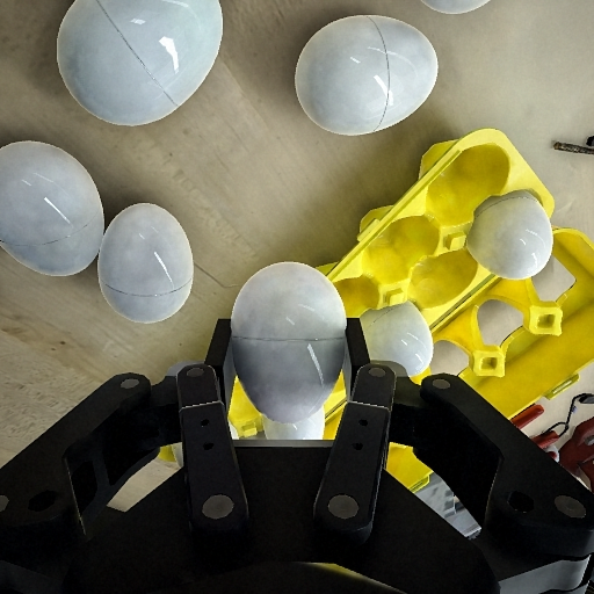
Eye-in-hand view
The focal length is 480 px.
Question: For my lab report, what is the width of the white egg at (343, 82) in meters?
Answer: 0.058 m

